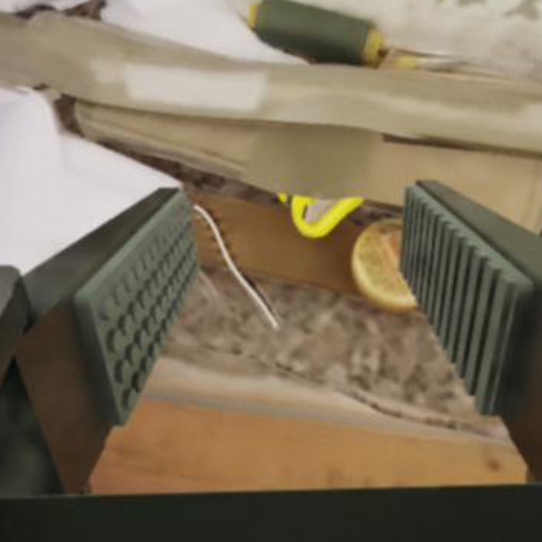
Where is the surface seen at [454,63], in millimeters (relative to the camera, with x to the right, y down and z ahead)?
(89, -101, 200)

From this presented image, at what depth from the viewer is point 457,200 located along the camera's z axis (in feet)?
0.266

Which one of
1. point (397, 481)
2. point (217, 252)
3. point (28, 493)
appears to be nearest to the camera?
point (28, 493)

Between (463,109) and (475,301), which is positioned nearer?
(475,301)

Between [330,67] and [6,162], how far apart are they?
5.20 inches

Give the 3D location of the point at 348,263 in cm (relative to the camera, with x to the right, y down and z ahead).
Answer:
(3.3, -0.3, 17.5)

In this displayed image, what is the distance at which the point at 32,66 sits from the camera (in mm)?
191

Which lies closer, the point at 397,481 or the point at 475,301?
the point at 475,301

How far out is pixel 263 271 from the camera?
0.177m

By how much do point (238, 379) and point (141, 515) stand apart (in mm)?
146

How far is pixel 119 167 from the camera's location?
177 millimetres

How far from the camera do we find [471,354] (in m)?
0.062

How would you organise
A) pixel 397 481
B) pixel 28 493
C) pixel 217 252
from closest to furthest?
pixel 28 493 → pixel 397 481 → pixel 217 252

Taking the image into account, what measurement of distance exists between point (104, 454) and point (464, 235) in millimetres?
149

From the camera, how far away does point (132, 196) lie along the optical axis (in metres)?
0.175

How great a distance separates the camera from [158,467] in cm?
15.6

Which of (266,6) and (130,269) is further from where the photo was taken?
(266,6)

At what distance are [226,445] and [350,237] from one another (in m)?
0.096

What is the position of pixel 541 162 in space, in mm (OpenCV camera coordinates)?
(109, -44, 164)

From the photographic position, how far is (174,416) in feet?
0.529

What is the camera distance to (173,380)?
0.169 meters

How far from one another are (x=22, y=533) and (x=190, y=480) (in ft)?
0.472

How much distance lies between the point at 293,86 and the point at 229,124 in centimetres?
3.1
